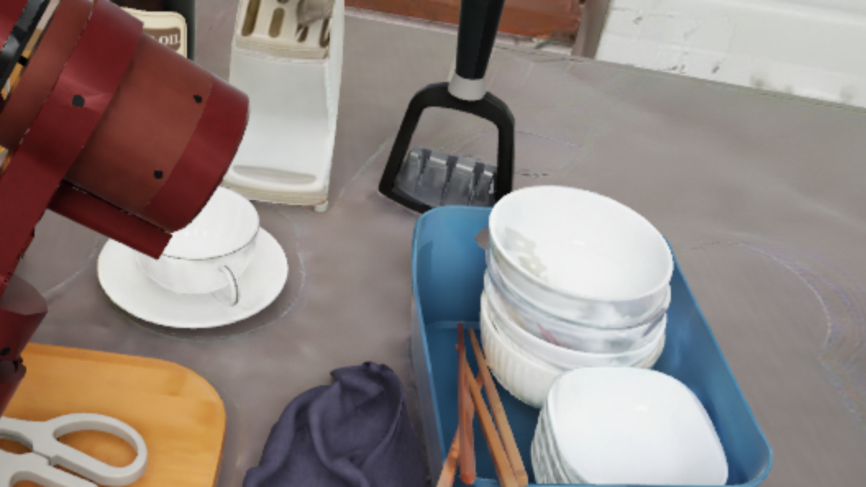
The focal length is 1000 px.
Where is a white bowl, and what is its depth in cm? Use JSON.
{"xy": [579, 241], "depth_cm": 67.8}
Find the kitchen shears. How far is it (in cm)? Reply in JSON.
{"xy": [50, 448], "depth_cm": 57.1}
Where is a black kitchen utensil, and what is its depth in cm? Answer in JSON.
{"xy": [437, 187], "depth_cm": 83.6}
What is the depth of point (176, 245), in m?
0.746
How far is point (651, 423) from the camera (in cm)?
60.6
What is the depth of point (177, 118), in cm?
34.2
